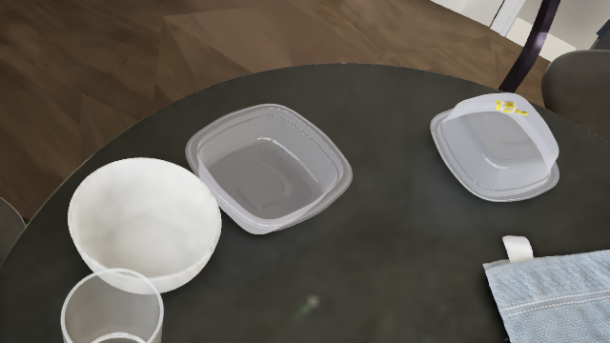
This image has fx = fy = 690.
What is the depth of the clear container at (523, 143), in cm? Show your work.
Real size ≈ 16.4 cm
Edges: (471, 98), (526, 199)
Size in pixels = √((526 - 471)² + (199 - 98)²) = 115 px
Depth = focal length × real size / size in pixels = 690 × 16.4 / 115 = 98.4 cm
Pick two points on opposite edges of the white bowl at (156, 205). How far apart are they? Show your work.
Real size ≈ 16.3 cm
Edges: (71, 198), (216, 243)
Size in pixels = √((216 - 71)² + (243 - 198)²) = 152 px
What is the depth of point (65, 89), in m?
1.88
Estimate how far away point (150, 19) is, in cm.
211.7
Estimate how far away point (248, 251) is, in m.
0.84
